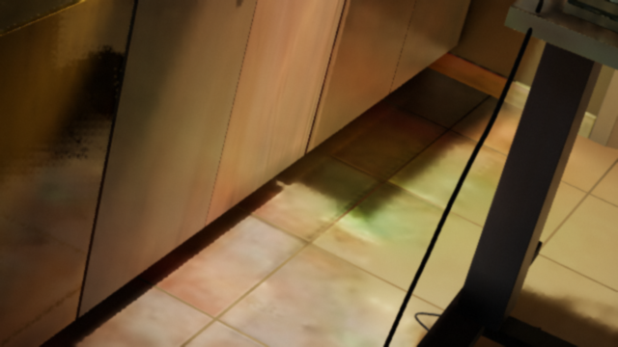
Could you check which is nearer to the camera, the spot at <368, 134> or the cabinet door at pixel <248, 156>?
The cabinet door at pixel <248, 156>.

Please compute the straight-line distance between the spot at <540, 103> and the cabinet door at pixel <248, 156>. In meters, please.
0.60 metres.

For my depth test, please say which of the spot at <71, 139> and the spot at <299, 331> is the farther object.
The spot at <299, 331>.

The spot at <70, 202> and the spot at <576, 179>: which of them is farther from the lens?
The spot at <576, 179>.

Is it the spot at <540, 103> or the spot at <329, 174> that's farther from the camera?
The spot at <329, 174>.

